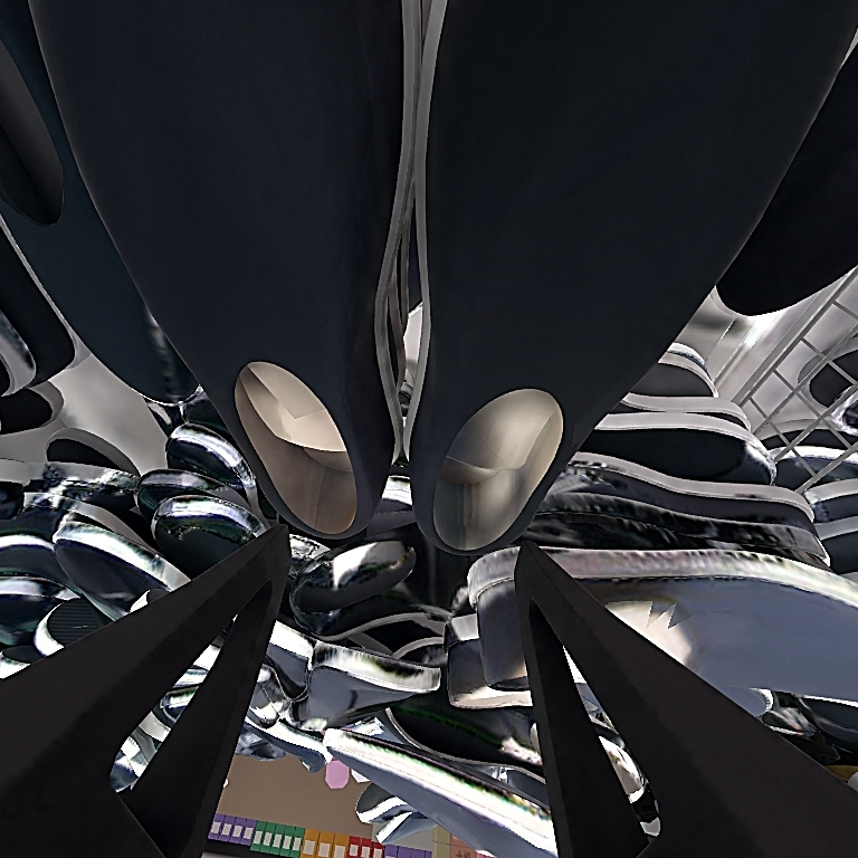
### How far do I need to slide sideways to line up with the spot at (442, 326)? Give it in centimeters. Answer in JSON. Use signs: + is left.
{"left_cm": -1.0}

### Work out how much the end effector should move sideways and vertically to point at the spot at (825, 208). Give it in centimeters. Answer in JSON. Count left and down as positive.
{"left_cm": -25.0, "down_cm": -9.2}

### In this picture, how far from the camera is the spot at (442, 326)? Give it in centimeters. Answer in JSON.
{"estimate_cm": 10.8}

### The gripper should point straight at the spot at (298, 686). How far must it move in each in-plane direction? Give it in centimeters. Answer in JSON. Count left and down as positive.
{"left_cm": 10.7, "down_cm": 30.2}

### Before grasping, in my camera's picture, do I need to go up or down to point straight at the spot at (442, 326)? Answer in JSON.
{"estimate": "up"}

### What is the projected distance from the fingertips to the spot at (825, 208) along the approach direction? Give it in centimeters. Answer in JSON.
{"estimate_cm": 20.4}

